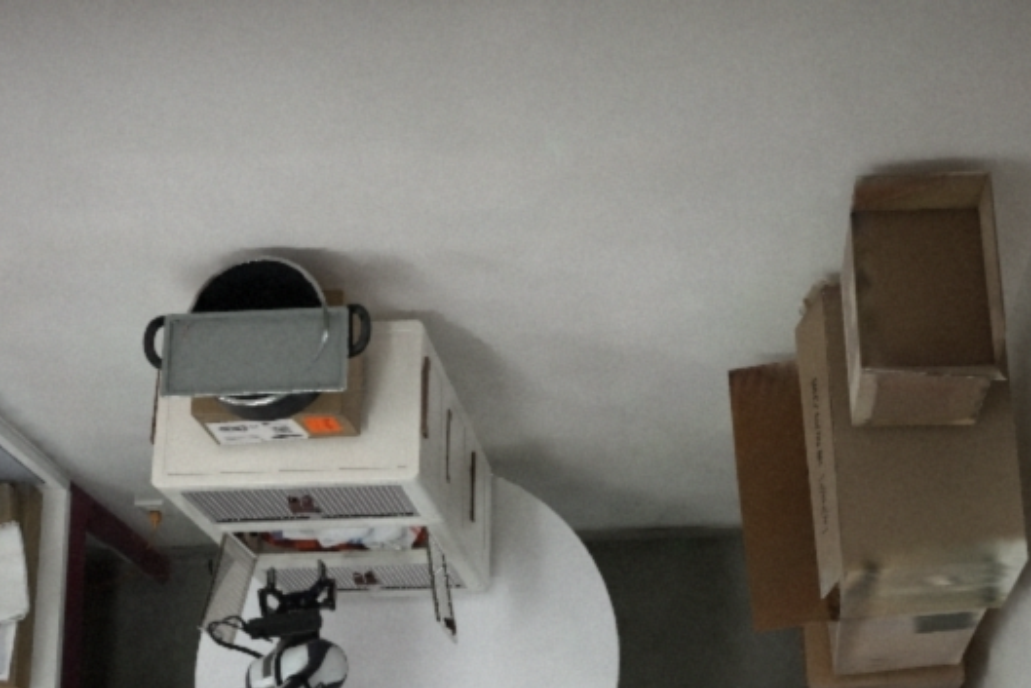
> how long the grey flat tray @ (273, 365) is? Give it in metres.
That's around 0.30 m.
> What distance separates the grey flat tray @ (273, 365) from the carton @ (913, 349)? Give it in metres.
Approximately 1.03 m.
